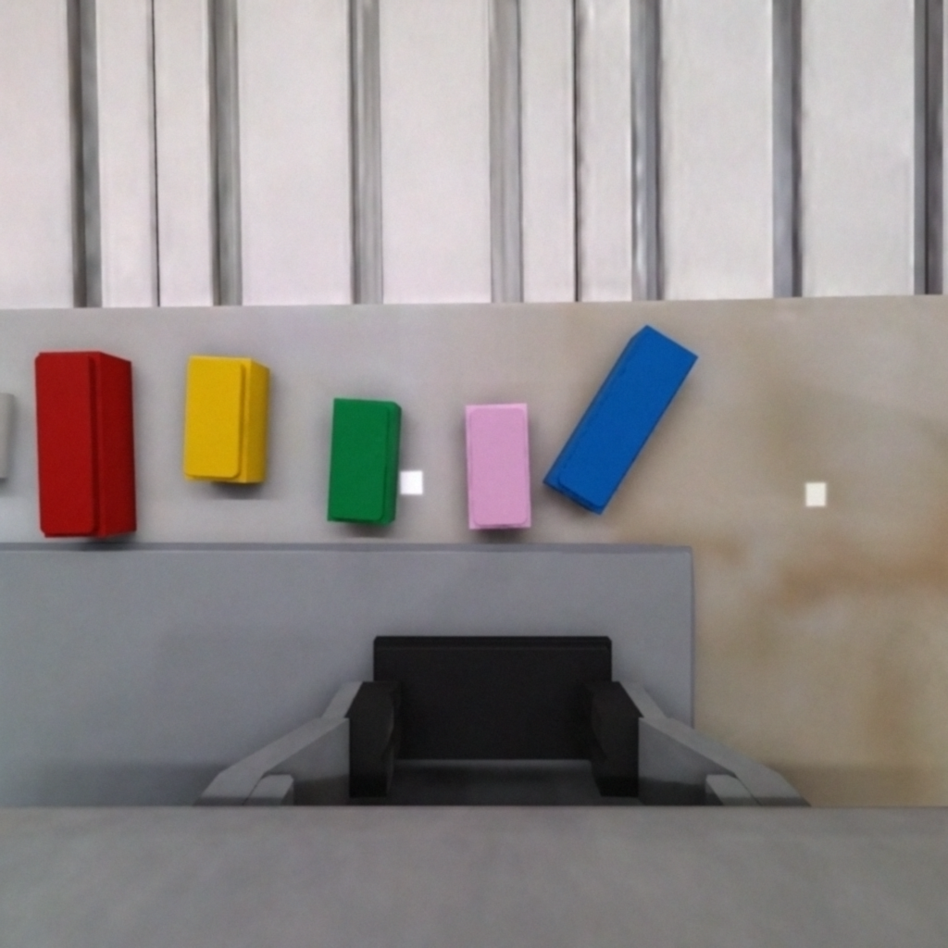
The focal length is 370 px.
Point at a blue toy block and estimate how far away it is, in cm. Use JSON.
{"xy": [615, 404], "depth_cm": 9.4}
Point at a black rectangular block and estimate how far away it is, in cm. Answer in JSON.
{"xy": [491, 710], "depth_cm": 9.9}
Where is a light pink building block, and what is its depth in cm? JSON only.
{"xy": [507, 447], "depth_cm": 9.5}
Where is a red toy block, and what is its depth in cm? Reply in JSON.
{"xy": [103, 427], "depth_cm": 9.7}
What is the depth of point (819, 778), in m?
0.107
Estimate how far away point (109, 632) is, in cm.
10.3
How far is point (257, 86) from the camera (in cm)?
10.6
